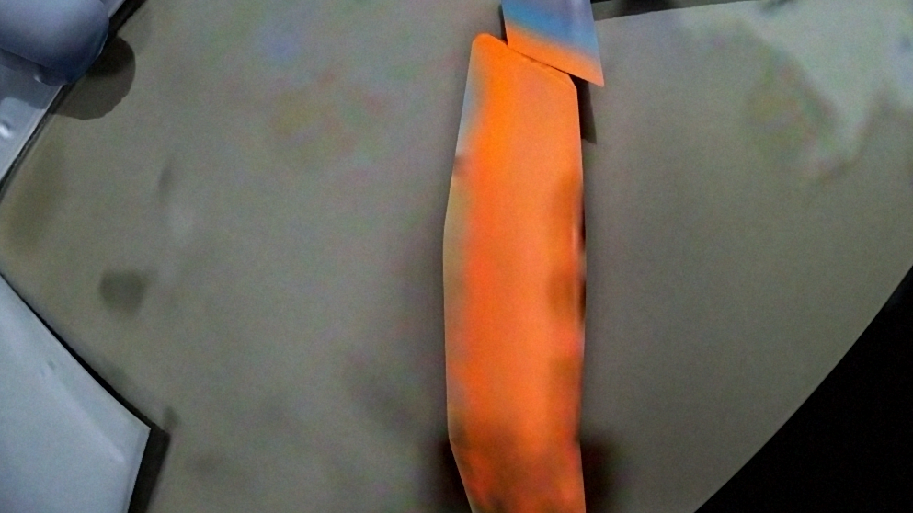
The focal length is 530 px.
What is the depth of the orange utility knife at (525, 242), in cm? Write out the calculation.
Real size ≈ 3.1 cm
Edges: (443, 239), (585, 245)
Size in the image = √((585 − 443)² + (245 − 239)²) = 142 px
Depth = focal length × real size ÷ size in the image = 530 × 3.1 ÷ 142 = 11.6 cm
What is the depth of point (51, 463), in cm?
11.5
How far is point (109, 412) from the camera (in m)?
0.117
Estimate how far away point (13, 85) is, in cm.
11.7
